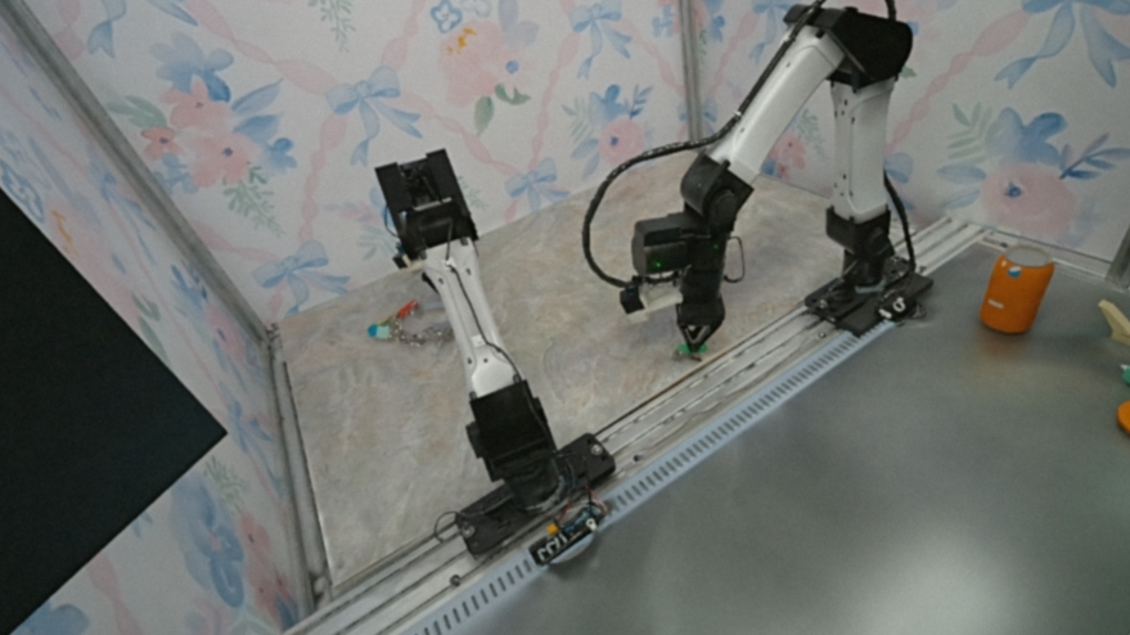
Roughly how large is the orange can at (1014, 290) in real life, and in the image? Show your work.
Actual span ≈ 12.4 cm
Opposite edges: (999, 330), (1033, 245)
Span in the image = √((1033 − 999)² + (330 − 245)²) = 92 px
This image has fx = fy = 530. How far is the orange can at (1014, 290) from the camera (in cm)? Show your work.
Depth = focal length × actual span / span in the image = 530 × 12.4 / 92 = 71.4 cm
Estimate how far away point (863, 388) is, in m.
0.736
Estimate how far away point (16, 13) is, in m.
0.760
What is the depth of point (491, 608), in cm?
58.1
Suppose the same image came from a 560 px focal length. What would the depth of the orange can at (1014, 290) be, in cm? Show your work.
Depth = focal length × actual span / span in the image = 560 × 12.4 / 92 = 75.5 cm
